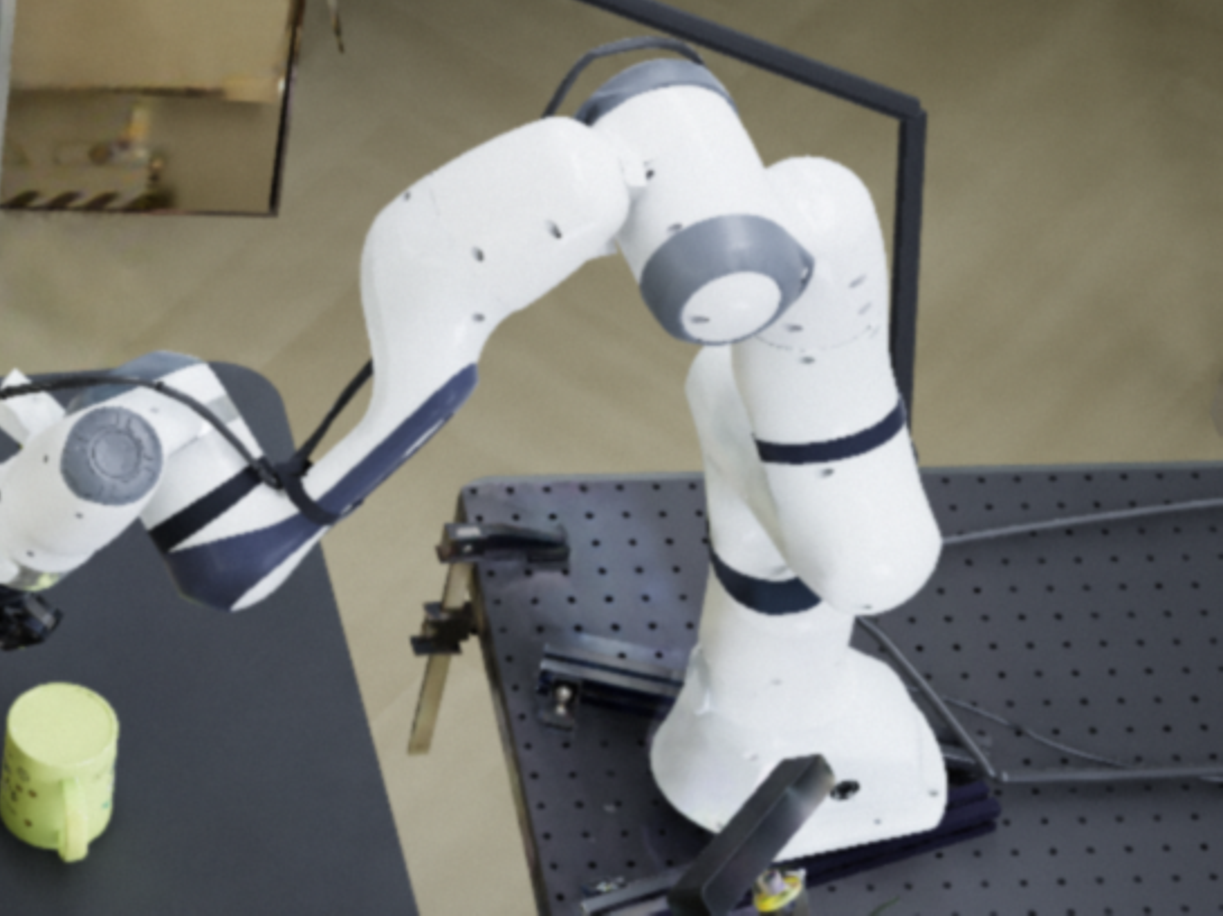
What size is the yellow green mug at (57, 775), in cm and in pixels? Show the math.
True size ≈ 12.5 cm
Endpoints: (50, 848), (67, 685)
Size in pixels = sqrt((67 - 50)^2 + (848 - 685)^2) = 164 px
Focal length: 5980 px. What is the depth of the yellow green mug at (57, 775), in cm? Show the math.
Depth = focal length * true size / size in pixels = 5980 * 12.5 / 164 = 455.8 cm
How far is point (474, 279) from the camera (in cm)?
401.6
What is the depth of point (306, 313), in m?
6.028
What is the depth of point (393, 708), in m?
5.654
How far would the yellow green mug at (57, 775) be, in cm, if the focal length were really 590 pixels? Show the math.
Depth = focal length * true size / size in pixels = 590 * 12.5 / 164 = 45.0 cm
